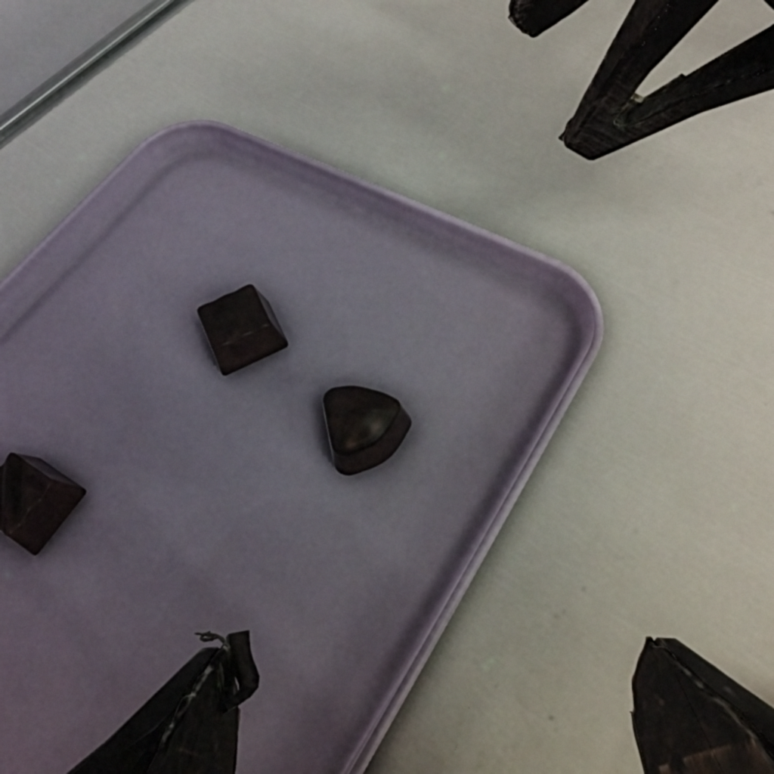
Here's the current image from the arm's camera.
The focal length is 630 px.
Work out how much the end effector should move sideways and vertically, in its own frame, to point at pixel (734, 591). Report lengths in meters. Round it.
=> 0.10m right, 0.06m down
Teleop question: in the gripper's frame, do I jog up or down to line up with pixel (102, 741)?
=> down
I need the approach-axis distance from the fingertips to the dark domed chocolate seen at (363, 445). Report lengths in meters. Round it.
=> 0.12m
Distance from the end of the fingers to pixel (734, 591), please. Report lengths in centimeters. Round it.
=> 14cm
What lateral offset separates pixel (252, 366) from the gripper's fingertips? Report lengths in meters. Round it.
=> 0.06m left
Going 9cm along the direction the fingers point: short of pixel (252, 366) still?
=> yep
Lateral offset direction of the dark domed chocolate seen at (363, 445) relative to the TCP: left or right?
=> left
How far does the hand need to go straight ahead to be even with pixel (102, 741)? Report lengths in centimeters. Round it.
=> 7cm
